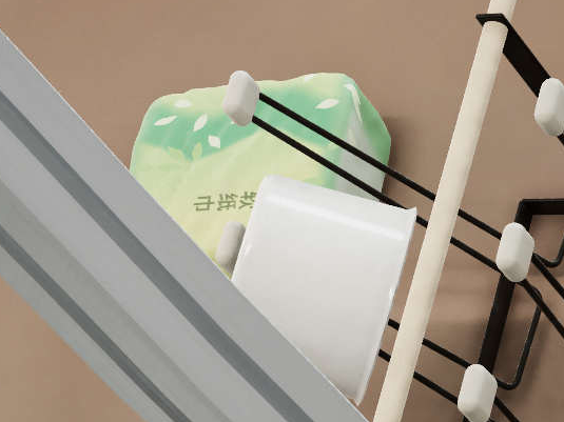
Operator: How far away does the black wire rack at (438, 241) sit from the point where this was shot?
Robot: 1.38 meters
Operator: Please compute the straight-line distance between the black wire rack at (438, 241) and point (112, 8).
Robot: 0.48 meters
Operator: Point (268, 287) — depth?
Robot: 1.42 meters
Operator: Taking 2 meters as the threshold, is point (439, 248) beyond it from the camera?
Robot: no
